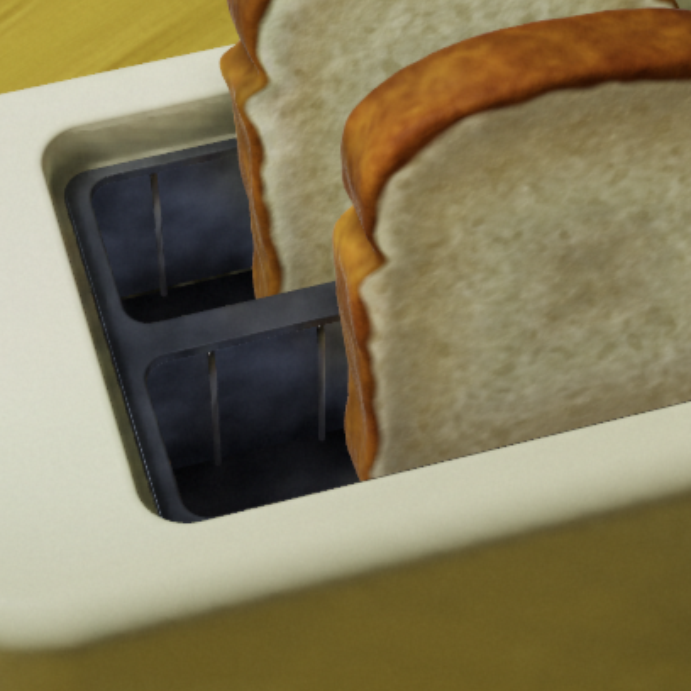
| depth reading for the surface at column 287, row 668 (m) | 0.48 |
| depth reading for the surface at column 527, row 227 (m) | 0.47 |
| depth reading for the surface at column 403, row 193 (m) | 0.46 |
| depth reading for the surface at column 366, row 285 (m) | 0.47 |
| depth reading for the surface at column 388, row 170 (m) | 0.46 |
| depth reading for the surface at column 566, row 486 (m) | 0.47 |
